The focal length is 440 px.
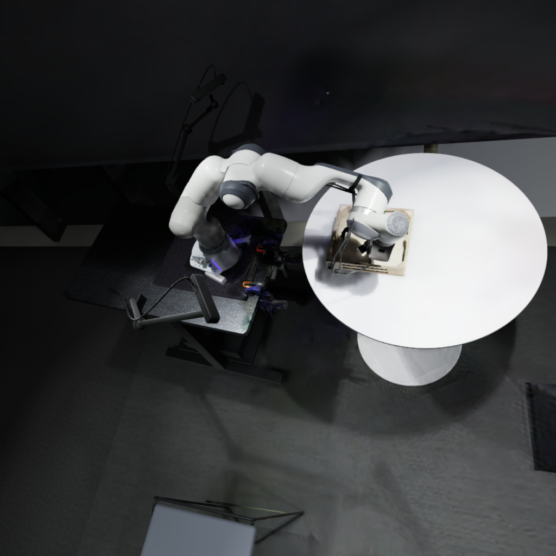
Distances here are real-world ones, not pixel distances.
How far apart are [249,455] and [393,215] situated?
1.760 meters

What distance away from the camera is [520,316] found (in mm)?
2510

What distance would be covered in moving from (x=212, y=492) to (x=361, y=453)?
85.4 cm

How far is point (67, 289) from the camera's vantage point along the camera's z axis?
2.047 meters

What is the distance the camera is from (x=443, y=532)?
2.080 m

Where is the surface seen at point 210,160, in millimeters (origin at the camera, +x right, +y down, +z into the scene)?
(-205, -357, 1333)

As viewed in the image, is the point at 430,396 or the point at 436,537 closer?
the point at 436,537

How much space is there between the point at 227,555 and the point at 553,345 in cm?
198.8

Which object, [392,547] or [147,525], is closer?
[392,547]

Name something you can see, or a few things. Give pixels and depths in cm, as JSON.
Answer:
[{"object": "bar stool", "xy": [172, 539], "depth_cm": 157.9}]

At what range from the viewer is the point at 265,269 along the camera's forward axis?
1.840 m

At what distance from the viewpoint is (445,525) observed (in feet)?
6.864

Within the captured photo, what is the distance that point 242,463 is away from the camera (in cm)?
245.7

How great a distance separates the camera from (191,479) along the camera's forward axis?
8.132 feet

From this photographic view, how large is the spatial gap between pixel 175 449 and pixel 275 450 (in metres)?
0.610

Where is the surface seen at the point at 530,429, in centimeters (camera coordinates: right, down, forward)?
(127.9, 76.5, 221.2)

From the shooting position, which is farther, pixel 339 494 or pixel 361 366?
pixel 361 366

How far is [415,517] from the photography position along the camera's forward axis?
2.138 metres
